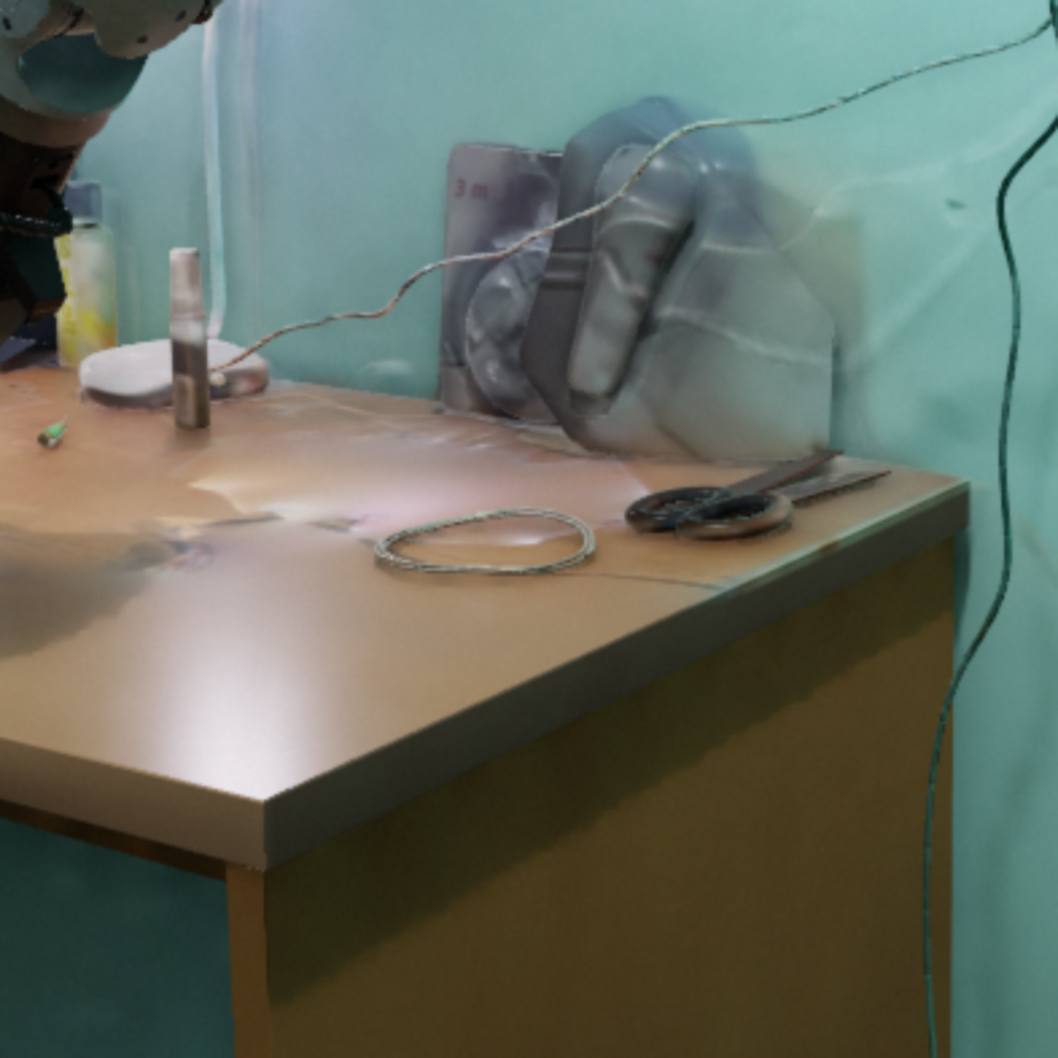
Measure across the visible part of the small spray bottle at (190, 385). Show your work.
True size ~ 7.1 cm
Edges: (187, 312), (193, 428)
Size in pixels = sqrt((193 - 187)**2 + (428 - 312)**2) = 116 px
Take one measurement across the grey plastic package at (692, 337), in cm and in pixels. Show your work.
True size ~ 16.0 cm
Edges: (567, 435), (788, 263)
Size in pixels = sqrt((788 - 567)**2 + (435 - 263)**2) = 280 px
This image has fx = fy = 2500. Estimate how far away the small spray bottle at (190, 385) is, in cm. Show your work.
Depth = focal length * true size / size in pixels = 2500 * 7.1 / 116 = 153.0 cm
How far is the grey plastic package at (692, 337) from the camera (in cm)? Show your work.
Depth = focal length * true size / size in pixels = 2500 * 16.0 / 280 = 142.9 cm
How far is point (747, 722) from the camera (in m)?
1.22
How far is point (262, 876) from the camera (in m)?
0.94
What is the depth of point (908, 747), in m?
1.36
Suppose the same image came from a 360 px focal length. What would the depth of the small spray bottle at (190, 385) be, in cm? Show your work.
Depth = focal length * true size / size in pixels = 360 * 7.1 / 116 = 22.0 cm
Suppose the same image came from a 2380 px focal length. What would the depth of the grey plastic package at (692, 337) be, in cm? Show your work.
Depth = focal length * true size / size in pixels = 2380 * 16.0 / 280 = 136.0 cm
